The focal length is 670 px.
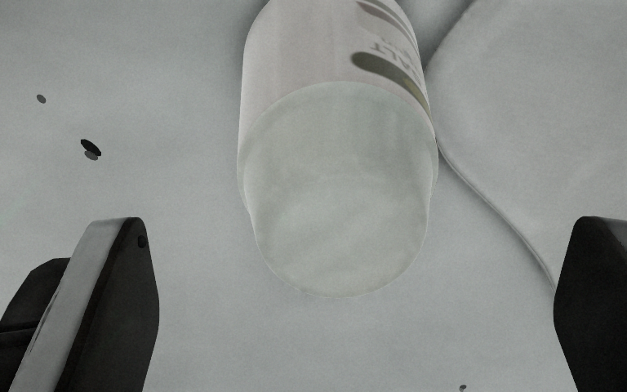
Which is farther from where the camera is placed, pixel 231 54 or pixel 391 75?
pixel 231 54

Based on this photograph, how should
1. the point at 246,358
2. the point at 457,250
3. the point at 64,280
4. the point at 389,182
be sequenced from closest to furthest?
the point at 64,280 → the point at 389,182 → the point at 457,250 → the point at 246,358

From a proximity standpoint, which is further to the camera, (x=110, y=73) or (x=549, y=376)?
(x=549, y=376)

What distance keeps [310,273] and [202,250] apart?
93 millimetres

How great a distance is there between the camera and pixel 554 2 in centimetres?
15.1

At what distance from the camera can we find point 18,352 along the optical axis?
0.074 m

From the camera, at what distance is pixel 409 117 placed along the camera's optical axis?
4.53 inches

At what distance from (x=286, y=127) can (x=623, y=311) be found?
5.7 cm

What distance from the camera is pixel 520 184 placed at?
0.179 m

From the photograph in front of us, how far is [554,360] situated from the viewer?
9.01 inches

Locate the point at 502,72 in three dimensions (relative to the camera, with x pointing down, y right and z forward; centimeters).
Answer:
(-3.0, 4.5, 16.0)

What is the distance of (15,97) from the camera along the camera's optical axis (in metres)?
0.169

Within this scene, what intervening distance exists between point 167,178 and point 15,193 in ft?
0.142

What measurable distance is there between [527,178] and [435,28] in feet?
0.159

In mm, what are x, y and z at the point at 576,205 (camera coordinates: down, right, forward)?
(3, 73, 184)

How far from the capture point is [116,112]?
0.172m

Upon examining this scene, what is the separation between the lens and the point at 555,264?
196mm
